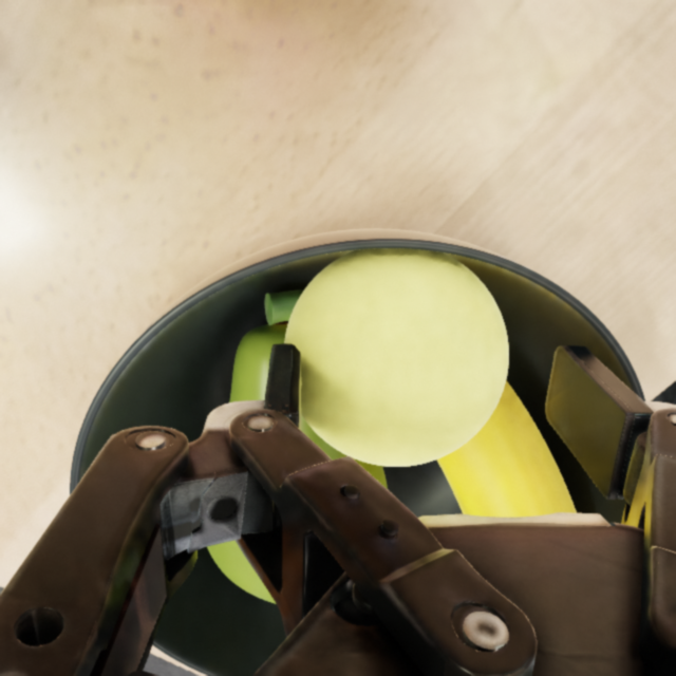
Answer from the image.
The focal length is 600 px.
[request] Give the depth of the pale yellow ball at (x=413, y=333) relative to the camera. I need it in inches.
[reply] 5.2in.
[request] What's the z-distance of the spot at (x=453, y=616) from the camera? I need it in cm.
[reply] 6.7cm.
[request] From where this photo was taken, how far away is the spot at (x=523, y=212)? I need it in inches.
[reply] 8.2in.
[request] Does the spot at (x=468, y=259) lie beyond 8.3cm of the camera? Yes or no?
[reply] Yes.
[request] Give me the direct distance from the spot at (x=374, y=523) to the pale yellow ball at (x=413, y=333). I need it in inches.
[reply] 2.3in.
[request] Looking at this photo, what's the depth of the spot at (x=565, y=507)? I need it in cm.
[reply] 18.6cm.
